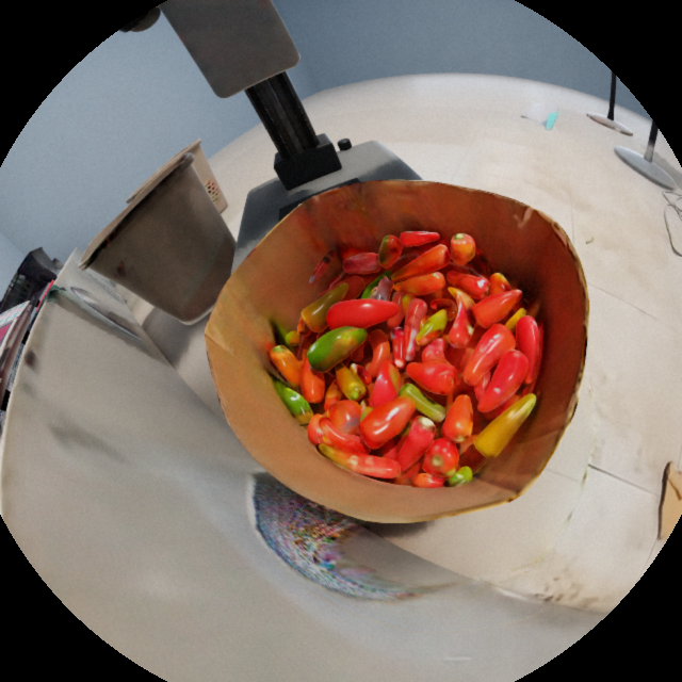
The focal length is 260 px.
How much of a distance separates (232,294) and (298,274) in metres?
0.129

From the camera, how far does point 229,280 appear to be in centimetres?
28.9

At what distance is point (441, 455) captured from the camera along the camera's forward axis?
242 millimetres

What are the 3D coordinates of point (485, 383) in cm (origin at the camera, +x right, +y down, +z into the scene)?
(16.4, 4.8, 26.6)

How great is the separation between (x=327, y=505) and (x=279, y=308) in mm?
296

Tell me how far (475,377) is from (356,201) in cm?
29.1

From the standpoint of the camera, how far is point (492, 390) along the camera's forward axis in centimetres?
23.3

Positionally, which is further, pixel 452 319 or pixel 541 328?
pixel 452 319

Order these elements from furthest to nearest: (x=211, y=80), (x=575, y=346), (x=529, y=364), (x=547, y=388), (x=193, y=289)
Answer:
(x=193, y=289) → (x=211, y=80) → (x=529, y=364) → (x=547, y=388) → (x=575, y=346)

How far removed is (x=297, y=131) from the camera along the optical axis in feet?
1.574

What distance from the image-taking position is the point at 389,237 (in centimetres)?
37.1

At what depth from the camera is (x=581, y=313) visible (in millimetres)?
148

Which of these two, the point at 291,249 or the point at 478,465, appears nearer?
the point at 478,465

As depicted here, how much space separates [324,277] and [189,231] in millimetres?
419

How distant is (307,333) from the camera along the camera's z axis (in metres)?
0.397

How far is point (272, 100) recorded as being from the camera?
0.392 m

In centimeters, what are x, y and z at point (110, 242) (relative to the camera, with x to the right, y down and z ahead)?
(-53.4, -22.8, 41.4)
